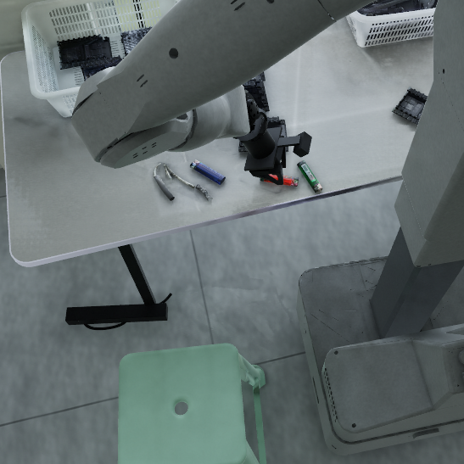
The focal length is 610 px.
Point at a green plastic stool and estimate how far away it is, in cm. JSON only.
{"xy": [142, 399], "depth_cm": 137.7}
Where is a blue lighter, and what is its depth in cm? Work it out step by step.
Position in the image: (205, 170)
Endpoints: (191, 162), (223, 181)
Size in the image = √((223 − 191)² + (181 − 162)²) = 37 px
Real size ≈ 8.7 cm
Depth = focal length × real size / size in the image = 610 × 8.7 / 37 = 143.4 cm
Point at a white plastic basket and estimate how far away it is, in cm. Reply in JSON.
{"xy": [63, 93], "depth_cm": 131.3}
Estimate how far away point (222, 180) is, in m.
1.349
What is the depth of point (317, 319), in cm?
170.4
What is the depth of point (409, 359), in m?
1.432
